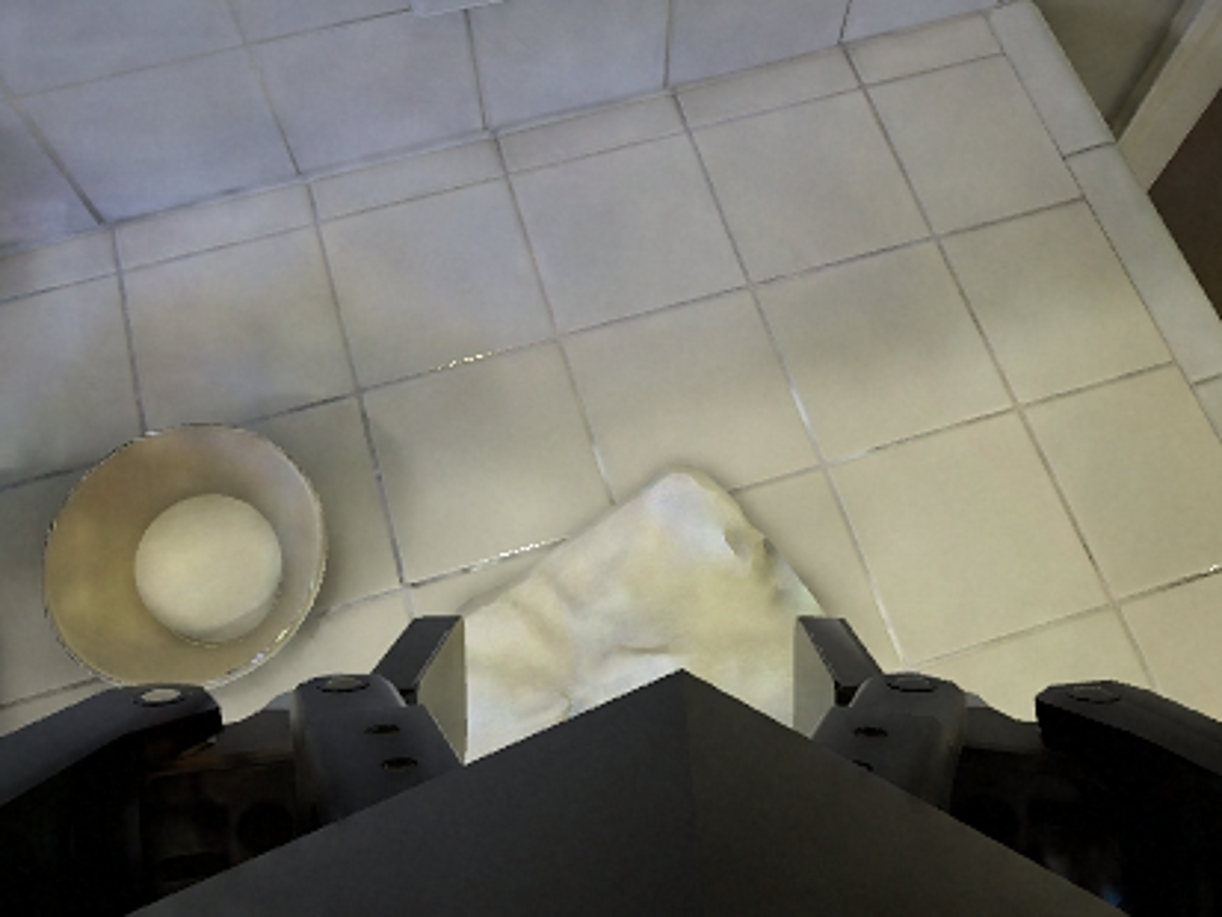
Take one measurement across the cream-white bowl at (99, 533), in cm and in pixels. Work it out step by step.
Physical size: about 12.4 cm
Edges: (42, 556), (325, 556)
Apparent size = 325 - 42 = 283 px
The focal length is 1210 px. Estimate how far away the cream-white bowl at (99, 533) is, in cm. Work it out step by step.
Depth = focal length * physical size / apparent size = 1210 * 12.4 / 283 = 53.0 cm
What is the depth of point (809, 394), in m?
0.650
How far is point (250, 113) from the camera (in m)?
0.644
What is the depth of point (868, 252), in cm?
68.9
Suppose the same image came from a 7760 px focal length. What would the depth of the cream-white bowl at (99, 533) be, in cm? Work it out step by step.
Depth = focal length * physical size / apparent size = 7760 * 12.4 / 283 = 340.0 cm
